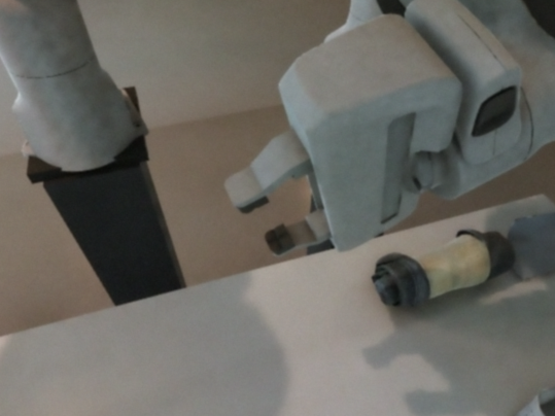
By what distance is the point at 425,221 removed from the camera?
61.17 inches

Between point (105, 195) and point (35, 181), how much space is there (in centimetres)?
9.6

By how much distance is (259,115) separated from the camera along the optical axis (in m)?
2.060

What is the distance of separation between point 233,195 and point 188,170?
160.6 centimetres

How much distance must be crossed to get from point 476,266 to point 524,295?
0.087 m

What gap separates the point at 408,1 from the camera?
0.293 meters

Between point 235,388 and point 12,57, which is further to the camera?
point 12,57

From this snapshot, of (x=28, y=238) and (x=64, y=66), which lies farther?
(x=28, y=238)

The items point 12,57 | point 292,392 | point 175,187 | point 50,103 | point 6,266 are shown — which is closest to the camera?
point 292,392

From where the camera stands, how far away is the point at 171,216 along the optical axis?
5.185ft

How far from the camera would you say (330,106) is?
16.6 centimetres

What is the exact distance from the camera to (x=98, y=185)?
627 mm

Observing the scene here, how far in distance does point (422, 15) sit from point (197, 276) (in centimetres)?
128.5

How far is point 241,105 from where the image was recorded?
2.126 m

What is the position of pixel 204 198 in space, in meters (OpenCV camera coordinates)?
(-0.300, -0.040, 1.651)

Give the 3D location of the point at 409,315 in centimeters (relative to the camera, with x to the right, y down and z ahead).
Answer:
(14.8, 12.1, 44.4)

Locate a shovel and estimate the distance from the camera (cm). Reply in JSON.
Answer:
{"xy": [486, 254], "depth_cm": 43.9}

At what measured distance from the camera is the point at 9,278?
1386 millimetres
